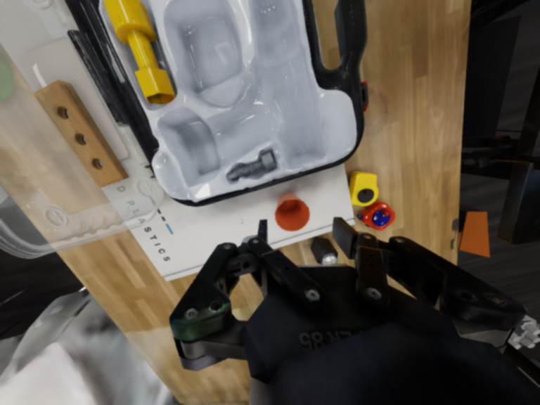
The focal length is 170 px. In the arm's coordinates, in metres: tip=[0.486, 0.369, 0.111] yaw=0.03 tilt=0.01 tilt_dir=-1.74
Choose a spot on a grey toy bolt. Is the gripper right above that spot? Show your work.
Grey toy bolt: at (268, 162)
Going straight down, the gripper lands at: (289, 201)
Error right in the image: about -0.028 m
Error up in the image: about 0.062 m
Image right, in the arm's axes = (cos(yaw), sin(yaw)) = (cos(0.03), sin(0.03)) = (1.000, 0.030)
Image up, in the arm's axes = (-sin(yaw), cos(yaw)) = (-0.030, 1.000)
Move = error right * image right + error up * image up = -0.028 * (1.000, 0.030) + 0.062 * (-0.030, 1.000) = (-0.030, 0.061) m
Target = tip + move = (0.486, 0.369) + (-0.030, 0.061) = (0.456, 0.430) m
Length of the move = sqrt((-0.030)^2 + 0.061^2) = 0.068 m
Lined up (within 0.02 m)? 0.068 >= 0.02, so no
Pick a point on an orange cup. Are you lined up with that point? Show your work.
Orange cup: at (289, 219)
Going straight down, the gripper lands at: (289, 201)
Error right in the image: about -0.003 m
Error up in the image: about -0.017 m
Image right, in the arm's axes = (cos(yaw), sin(yaw)) = (cos(0.03), sin(0.03)) = (1.000, 0.030)
Image up, in the arm's axes = (-sin(yaw), cos(yaw)) = (-0.030, 1.000)
Move = error right * image right + error up * image up = -0.003 * (1.000, 0.030) + (-0.017) * (-0.030, 1.000) = (-0.002, -0.017) m
Target = tip + move = (0.486, 0.369) + (-0.002, -0.017) = (0.484, 0.352) m
Length of the move = sqrt((-0.002)^2 + (-0.017)^2) = 0.017 m
Lined up (within 0.02 m)? 0.017 < 0.02, so yes
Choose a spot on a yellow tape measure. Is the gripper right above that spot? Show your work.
Yellow tape measure: at (369, 190)
Going straight down, the gripper lands at: (289, 201)
Error right in the image: about 0.157 m
Error up in the image: about -0.007 m (as if seen from straight overhead; perspective puts the point's pixel above the landing spot)
Image right, in the arm's axes = (cos(yaw), sin(yaw)) = (cos(0.03), sin(0.03)) = (1.000, 0.030)
Image up, in the arm's axes = (-sin(yaw), cos(yaw)) = (-0.030, 1.000)
Move = error right * image right + error up * image up = 0.157 * (1.000, 0.030) + (-0.007) * (-0.030, 1.000) = (0.157, -0.002) m
Target = tip + move = (0.486, 0.369) + (0.157, -0.002) = (0.643, 0.367) m
Length of the move = sqrt(0.157^2 + (-0.002)^2) = 0.157 m
Lined up (within 0.02 m)? 0.157 >= 0.02, so no
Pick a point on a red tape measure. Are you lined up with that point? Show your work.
Red tape measure: at (377, 212)
Going straight down, the gripper lands at: (289, 201)
Error right in the image: about 0.191 m
Error up in the image: about -0.058 m
Image right, in the arm's axes = (cos(yaw), sin(yaw)) = (cos(0.03), sin(0.03)) = (1.000, 0.030)
Image up, in the arm's axes = (-sin(yaw), cos(yaw)) = (-0.030, 1.000)
Move = error right * image right + error up * image up = 0.191 * (1.000, 0.030) + (-0.058) * (-0.030, 1.000) = (0.193, -0.052) m
Target = tip + move = (0.486, 0.369) + (0.193, -0.052) = (0.679, 0.317) m
Length of the move = sqrt(0.193^2 + (-0.052)^2) = 0.200 m
Lined up (within 0.02 m)? 0.200 >= 0.02, so no
